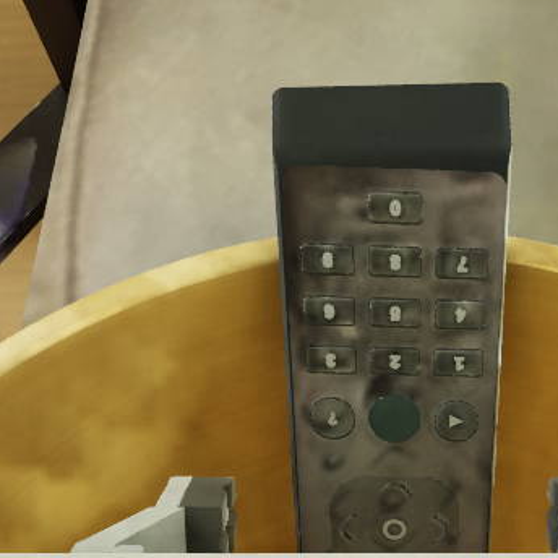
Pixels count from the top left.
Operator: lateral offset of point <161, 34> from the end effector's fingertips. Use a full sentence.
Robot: The arm's lateral step to align the jaws with point <161, 34> is 10.1 cm to the left.
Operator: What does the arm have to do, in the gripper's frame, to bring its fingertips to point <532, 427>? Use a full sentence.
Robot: My fingers reach point <532, 427> once I move 4.0 cm to the right, 0.8 cm up and 2.7 cm forward.
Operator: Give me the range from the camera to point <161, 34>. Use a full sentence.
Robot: The image puts point <161, 34> at a depth of 36.1 cm.
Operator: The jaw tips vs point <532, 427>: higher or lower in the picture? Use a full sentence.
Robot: The jaw tips are lower in the picture.
